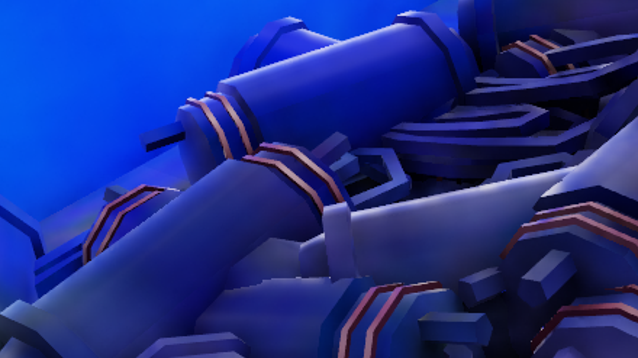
Estimate, in the real 3D scene, the distance from point (284,105) to point (97,57). Around 74 mm.
How far away does point (12,176) sit from the point where this was shot? Around 308 mm.
Give the depth of point (226,89) relative to the camera. Around 289 mm.
Let me know the depth of point (325,60). Around 294 mm.
Taking depth into account, what's the distance between point (12,176) and point (325,60)? Around 101 mm.
